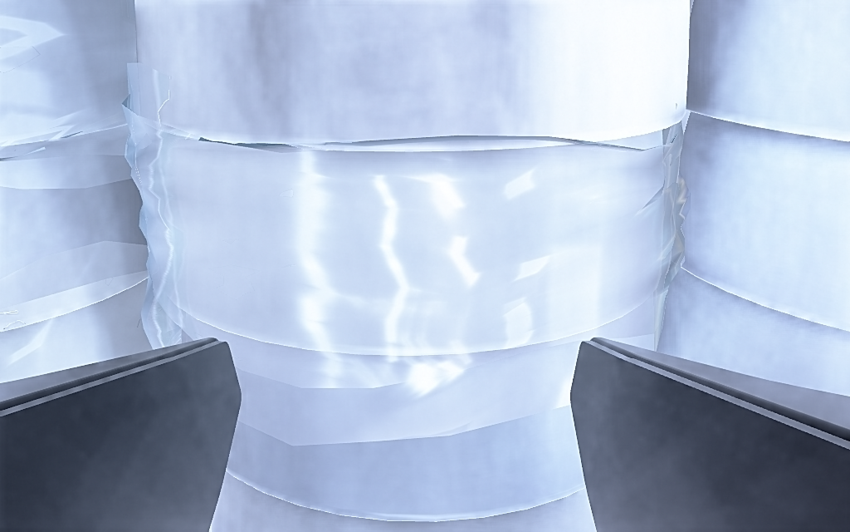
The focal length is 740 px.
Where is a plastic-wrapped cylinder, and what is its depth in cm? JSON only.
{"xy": [551, 238], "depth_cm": 11.5}
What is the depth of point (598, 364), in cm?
8.3
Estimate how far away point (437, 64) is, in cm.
11.0
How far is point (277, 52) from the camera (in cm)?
11.3
